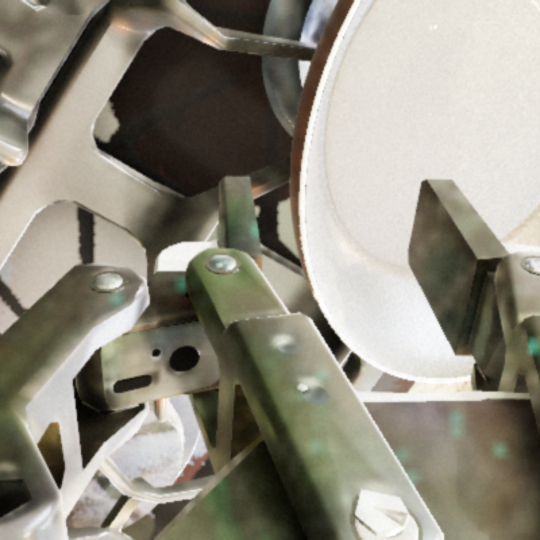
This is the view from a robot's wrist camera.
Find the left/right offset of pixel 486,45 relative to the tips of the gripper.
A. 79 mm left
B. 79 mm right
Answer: B
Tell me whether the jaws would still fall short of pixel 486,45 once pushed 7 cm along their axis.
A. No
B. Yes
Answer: B
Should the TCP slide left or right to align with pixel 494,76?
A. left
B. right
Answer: B
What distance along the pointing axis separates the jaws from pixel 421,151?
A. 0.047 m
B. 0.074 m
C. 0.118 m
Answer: C
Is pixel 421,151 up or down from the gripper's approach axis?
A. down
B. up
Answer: A
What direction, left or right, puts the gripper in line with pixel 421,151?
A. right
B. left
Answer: A
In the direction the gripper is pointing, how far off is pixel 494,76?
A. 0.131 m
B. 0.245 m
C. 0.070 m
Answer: A
